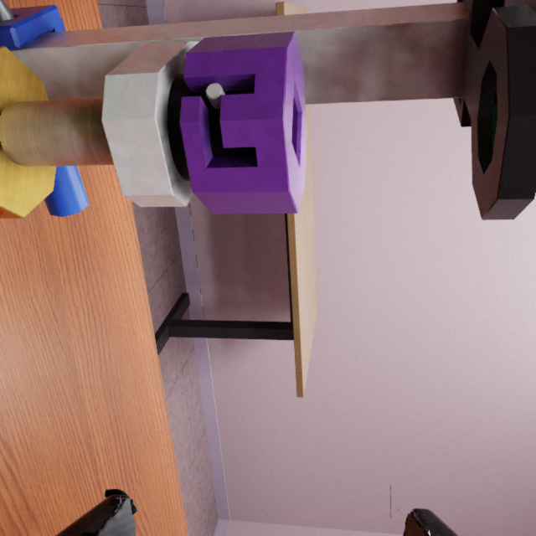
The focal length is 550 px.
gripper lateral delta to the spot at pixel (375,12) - Right by 0.030 m.
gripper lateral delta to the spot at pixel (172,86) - Left by 0.027 m.
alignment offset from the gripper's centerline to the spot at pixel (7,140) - Left by 0.073 m, then up by 0.056 m.
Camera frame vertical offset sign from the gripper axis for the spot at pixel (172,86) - Up.
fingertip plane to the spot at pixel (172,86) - 0.068 m.
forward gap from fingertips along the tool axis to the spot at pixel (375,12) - 0.130 m.
